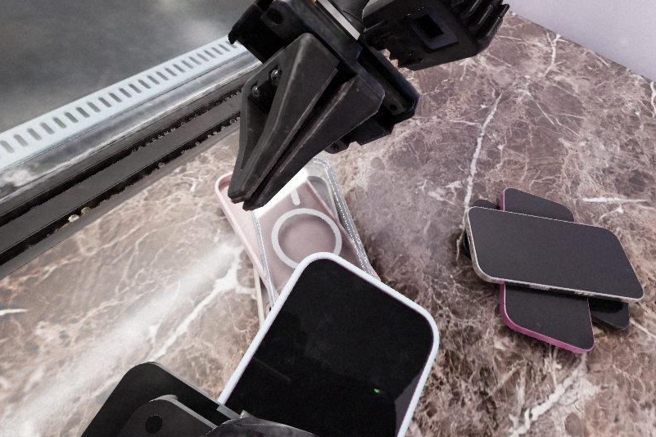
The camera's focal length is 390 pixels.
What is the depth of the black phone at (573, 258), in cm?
35.0
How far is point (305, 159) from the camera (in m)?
0.180
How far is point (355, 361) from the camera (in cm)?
17.2
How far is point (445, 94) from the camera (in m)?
0.502
